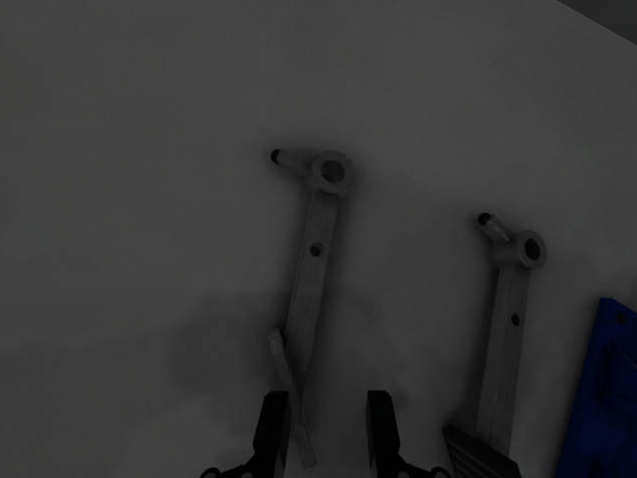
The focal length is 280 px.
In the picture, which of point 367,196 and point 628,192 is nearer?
point 367,196

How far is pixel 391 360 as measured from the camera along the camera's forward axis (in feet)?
0.519

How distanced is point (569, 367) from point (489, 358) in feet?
0.244

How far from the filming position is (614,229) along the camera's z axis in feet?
0.634

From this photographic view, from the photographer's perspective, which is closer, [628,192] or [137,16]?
[137,16]

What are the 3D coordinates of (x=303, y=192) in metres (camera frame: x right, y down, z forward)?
(-0.008, -0.027, 0.166)

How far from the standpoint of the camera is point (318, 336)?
155mm

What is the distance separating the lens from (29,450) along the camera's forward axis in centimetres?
13.3

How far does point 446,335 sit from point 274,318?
0.335 feet

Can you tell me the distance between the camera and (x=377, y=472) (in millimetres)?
80

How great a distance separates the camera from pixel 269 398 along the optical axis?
102 millimetres

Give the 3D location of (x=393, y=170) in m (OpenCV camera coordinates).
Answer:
(0.049, -0.043, 0.176)

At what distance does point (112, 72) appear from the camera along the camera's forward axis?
0.533 ft

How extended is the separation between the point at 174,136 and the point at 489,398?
219mm

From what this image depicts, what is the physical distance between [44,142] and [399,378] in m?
0.223

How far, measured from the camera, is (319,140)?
173 millimetres

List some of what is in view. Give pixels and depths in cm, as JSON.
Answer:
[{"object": "brake pedal", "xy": [480, 464], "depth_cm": 12.9}, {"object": "throttle pedal", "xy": [308, 293], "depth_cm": 14.1}]

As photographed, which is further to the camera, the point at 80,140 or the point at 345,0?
the point at 345,0
